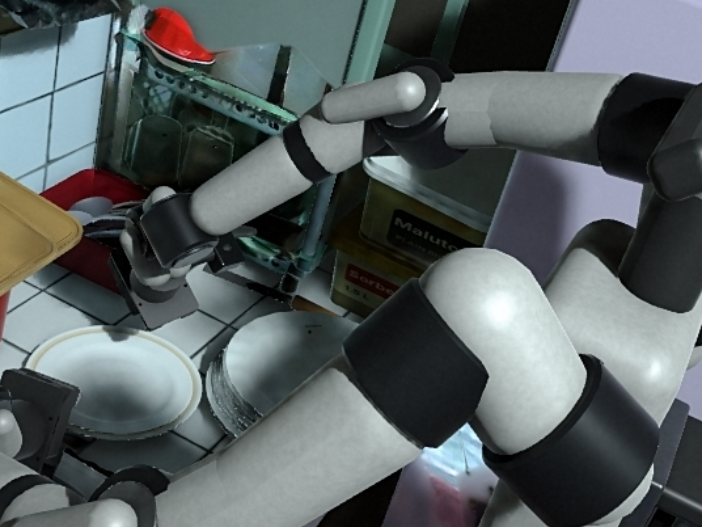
(1) what is the distance from camera to the orange rimmed plate at [81, 331] minus the distance to pixel [597, 393]
[centimeters] Round it. Return JSON.
Solution: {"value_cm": 70}
(2) what is the distance from camera to pixel [499, 144] minus the distance to pixel [347, 422]
[centimeters] Round it. Return JSON.
Solution: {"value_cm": 32}
(3) what is the distance from camera to pixel [108, 159] minus the distance to pixel [612, 117]
[centimeters] Round it. Return JSON.
Solution: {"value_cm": 69}
(4) what is the distance from camera to the white plate at [159, 382] minus the distance to pixel [159, 240]
[centimeters] Round it. Return JSON.
Solution: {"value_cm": 22}
(5) Where along the depth axis is pixel [292, 379], counting from the camera? [centimeters] Round it. Return JSON.
Solution: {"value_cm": 128}
(6) What is the true 3D distance from the orange rimmed plate at [81, 331] to the white plate at [159, 382]? [centimeters] Round it. Return JSON.
Solution: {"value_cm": 12}
